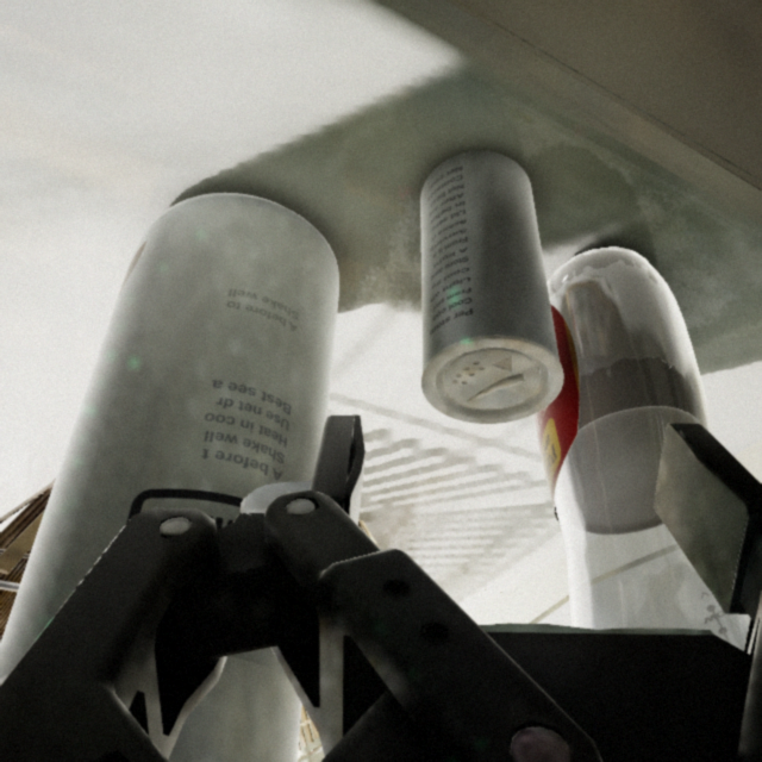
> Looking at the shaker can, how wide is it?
To fit around the shaker can, the fingers should spread 3.9 centimetres.
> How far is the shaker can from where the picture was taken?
The distance between the lens and the shaker can is 24.0 centimetres.
